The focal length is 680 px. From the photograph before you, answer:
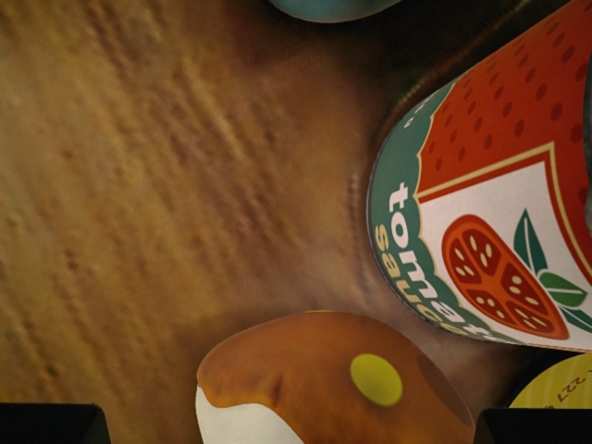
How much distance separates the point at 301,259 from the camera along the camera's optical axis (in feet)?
0.529

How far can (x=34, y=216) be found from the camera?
150 millimetres

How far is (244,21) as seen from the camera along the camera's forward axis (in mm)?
166

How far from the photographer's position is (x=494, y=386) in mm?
168

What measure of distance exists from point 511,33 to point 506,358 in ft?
0.280

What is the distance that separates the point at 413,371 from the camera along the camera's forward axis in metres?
0.119

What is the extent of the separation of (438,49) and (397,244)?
5.9cm

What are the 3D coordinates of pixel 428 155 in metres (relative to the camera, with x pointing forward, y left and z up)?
(0.132, -0.026, 0.013)

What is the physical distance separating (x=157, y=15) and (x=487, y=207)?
9.4 cm

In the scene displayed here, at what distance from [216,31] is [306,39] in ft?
0.073

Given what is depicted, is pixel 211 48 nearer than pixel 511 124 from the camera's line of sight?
No

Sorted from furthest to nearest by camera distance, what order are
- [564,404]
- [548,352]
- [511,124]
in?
[548,352], [564,404], [511,124]

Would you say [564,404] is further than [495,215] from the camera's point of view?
Yes

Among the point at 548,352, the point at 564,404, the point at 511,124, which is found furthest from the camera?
the point at 548,352

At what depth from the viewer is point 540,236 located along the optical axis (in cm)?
9.8

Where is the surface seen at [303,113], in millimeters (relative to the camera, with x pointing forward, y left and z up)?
(166, -2, 27)

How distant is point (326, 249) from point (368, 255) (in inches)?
0.41

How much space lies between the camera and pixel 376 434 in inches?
4.28

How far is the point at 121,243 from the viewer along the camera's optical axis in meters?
0.153

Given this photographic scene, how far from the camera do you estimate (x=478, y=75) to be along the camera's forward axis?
0.414ft

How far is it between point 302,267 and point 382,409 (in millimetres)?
56

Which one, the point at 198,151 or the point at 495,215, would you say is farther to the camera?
the point at 198,151

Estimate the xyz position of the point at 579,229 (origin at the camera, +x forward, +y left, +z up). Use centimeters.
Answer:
(8.9, -3.7, -0.1)
